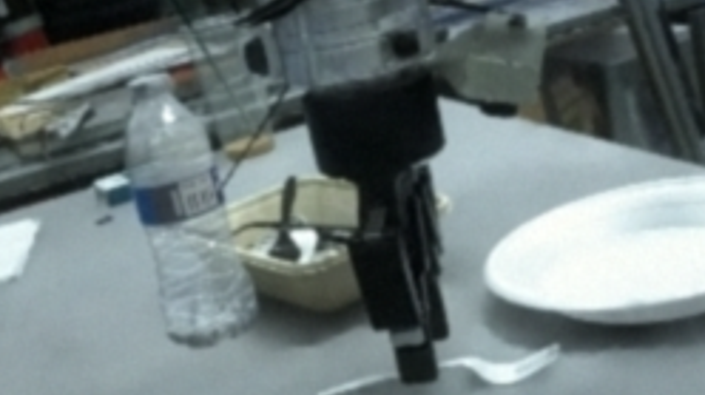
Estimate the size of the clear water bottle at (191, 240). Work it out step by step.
Actual size ≈ 17.9 cm
Endpoints: (156, 97), (217, 343)
Apparent size = √((217 - 156)² + (343 - 97)²) = 253 px
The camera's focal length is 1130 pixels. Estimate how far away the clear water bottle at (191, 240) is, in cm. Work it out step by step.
Depth = focal length × actual size / apparent size = 1130 × 17.9 / 253 = 79.9 cm
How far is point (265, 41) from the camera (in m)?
0.64
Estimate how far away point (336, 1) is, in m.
0.58
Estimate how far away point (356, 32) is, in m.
0.59
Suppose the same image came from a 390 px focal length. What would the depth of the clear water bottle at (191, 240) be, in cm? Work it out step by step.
Depth = focal length × actual size / apparent size = 390 × 17.9 / 253 = 27.6 cm
